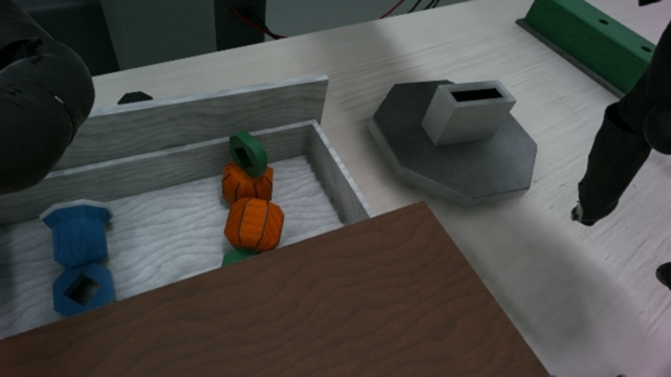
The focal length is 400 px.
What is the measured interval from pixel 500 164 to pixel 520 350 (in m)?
0.194

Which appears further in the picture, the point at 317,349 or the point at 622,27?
the point at 622,27

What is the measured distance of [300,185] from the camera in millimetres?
273

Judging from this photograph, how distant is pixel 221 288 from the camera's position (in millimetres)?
151

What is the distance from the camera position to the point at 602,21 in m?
0.465

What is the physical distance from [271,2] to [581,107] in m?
1.774

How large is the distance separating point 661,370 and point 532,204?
0.131 m

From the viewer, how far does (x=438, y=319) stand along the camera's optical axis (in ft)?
0.518

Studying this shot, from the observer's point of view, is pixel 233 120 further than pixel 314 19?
No

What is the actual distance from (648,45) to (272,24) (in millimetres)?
1590

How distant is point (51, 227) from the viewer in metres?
0.204

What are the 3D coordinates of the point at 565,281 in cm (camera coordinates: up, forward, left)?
(-6.4, 27.9, -16.0)

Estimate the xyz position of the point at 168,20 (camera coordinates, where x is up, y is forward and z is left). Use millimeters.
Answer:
(212, 507, 211)

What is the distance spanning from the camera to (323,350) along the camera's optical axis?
14.3 cm

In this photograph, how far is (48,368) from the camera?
0.125m

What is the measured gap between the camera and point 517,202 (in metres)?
0.319
